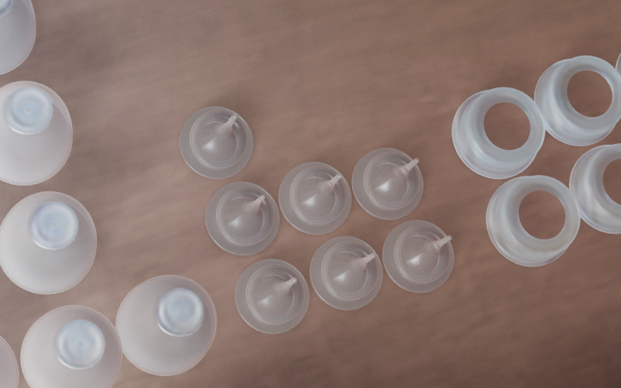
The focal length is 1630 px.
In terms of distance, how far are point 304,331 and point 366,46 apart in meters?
0.143

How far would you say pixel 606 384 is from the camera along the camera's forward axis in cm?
78.2

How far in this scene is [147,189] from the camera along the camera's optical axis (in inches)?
29.62

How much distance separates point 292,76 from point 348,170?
0.172ft

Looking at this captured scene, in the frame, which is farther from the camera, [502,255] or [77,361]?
[502,255]

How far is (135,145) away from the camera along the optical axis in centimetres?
75.5

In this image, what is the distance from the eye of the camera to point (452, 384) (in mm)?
765

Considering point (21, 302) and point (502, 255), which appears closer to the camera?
point (21, 302)

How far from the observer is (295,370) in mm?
750

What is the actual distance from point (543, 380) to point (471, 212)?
3.42 inches

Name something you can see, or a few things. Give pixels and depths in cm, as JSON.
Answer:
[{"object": "clear teat", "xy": [308, 198], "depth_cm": 74.9}, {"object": "collar ring", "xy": [606, 214], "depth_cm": 78.1}]

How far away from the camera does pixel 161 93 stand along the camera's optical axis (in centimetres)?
76.3

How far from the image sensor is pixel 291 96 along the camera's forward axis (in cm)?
77.7

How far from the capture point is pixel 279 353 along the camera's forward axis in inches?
29.54

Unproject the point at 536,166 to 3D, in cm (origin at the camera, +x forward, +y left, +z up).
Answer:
(79.7, -11.0, 1.4)

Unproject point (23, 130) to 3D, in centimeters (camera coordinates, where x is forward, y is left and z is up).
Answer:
(69.5, 12.2, 2.7)

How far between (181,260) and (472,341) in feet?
0.471

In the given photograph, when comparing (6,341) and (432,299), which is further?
(432,299)
